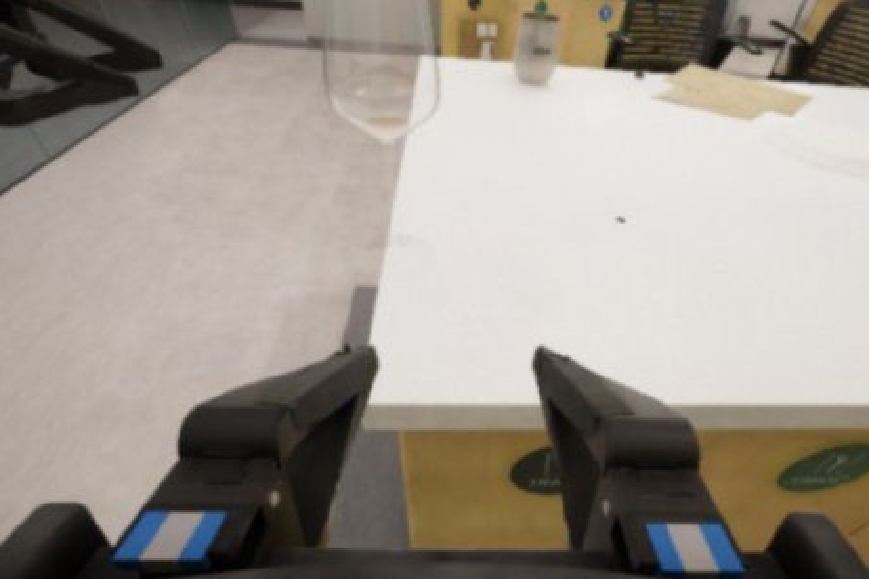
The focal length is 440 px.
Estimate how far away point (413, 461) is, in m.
0.421
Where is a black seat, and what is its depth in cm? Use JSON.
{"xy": [625, 41], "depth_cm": 170.6}
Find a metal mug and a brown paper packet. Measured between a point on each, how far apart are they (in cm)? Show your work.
Metal mug: at (537, 52), depth ≈ 84.1 cm
Brown paper packet: at (692, 98), depth ≈ 90.6 cm
Gap in the image plane ≈ 32.8 cm
Depth gap = 90.6 − 84.1 = 6.5 cm
Distance = √(gap in the image plane² + depth gap²) = √(32.8² + 6.5²) = 33.4 cm
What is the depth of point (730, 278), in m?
0.461
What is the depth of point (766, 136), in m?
0.785
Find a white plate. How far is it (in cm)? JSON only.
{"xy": [864, 148], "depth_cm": 72.6}
